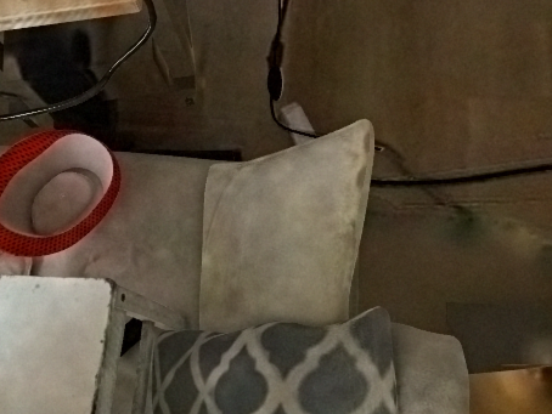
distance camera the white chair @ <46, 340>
It's roughly 67.7 centimetres from the lens.
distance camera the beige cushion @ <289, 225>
It's roughly 75.6 centimetres from the lens.
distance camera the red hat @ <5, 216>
It's roughly 93.4 centimetres from the lens.
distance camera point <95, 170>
It's roughly 101.9 centimetres from the lens.
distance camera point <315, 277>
It's roughly 72.5 centimetres from the lens.
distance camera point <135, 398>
It's roughly 78.2 centimetres from the lens.
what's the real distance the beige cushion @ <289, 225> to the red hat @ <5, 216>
Roughly 52.0 centimetres in a straight line.
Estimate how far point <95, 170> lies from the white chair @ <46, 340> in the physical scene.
My estimate is 42.0 centimetres.
